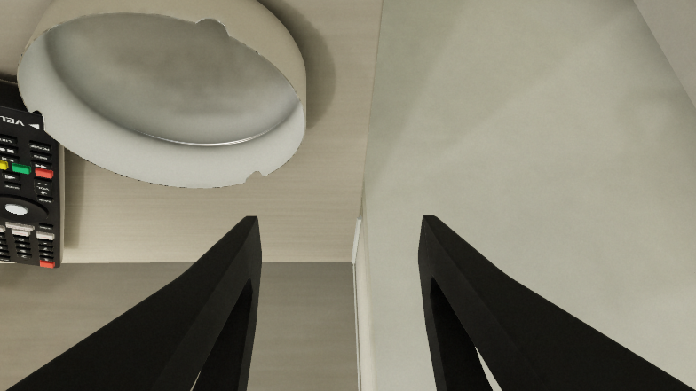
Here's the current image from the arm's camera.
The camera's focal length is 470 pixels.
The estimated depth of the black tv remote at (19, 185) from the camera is 255 millimetres.
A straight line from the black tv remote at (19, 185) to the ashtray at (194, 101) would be 118 millimetres long.
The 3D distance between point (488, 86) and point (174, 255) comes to 304 millimetres.
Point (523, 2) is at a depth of 465 millimetres.
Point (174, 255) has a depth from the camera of 398 millimetres.
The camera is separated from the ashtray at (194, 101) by 226 millimetres.
